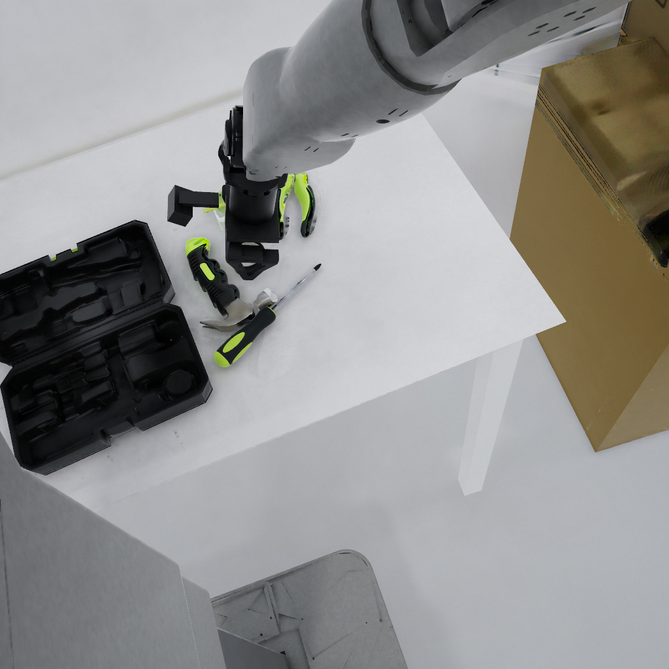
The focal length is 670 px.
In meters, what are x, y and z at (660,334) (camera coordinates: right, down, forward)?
(0.525, -0.001, 1.077)

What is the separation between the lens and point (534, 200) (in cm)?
142.1

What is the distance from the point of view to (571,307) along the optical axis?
4.572ft

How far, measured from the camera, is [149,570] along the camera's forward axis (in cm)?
49.1

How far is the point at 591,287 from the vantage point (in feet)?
4.18

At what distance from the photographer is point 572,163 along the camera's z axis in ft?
3.94

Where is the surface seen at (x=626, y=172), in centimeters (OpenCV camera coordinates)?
(46.9, -26.1, 107.6)

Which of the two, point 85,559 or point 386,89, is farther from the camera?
point 386,89

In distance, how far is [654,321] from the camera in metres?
1.08

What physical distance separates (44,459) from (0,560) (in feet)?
1.79

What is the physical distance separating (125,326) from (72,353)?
75 millimetres

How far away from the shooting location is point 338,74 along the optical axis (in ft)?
1.59

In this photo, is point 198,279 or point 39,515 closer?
point 39,515

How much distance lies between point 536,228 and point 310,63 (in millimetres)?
1052

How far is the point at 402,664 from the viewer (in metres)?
1.13

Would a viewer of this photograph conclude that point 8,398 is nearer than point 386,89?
No

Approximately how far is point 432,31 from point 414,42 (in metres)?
0.01

